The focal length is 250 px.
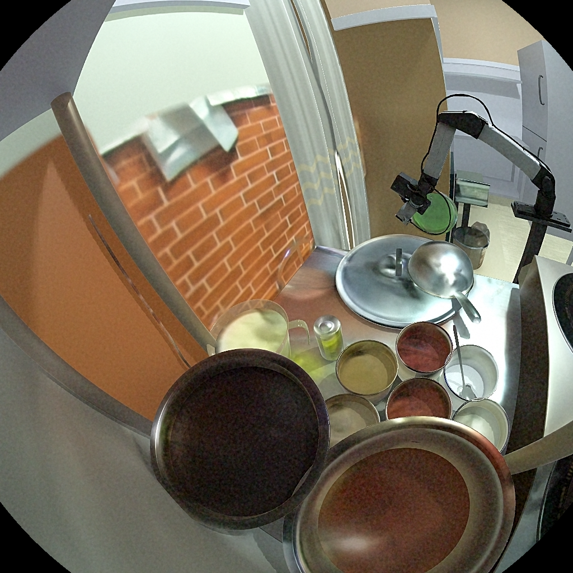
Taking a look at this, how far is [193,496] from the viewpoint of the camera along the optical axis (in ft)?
0.904

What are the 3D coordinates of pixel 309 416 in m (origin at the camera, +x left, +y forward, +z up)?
(-0.035, 0.347, -0.203)

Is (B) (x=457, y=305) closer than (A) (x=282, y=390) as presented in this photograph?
No

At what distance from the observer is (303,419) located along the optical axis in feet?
1.136

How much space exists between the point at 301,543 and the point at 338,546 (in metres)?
0.092

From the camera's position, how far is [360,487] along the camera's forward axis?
29.2cm

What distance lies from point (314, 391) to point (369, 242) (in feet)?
1.981

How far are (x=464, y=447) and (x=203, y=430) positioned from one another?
1.373ft

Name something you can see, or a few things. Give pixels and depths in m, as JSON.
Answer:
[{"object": "steel pot lid", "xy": [371, 268], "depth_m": 0.691}]

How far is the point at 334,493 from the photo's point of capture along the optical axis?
29.4cm

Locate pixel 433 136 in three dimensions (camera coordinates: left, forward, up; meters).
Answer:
(-0.432, 0.542, 0.442)

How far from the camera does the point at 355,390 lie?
1.392 ft

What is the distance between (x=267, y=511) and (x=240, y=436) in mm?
134

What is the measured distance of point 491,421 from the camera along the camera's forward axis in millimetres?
283

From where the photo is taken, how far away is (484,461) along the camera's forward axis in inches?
7.65

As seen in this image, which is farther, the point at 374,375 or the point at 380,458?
the point at 374,375

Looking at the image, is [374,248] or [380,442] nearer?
[380,442]

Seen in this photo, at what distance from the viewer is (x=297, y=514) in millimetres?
217
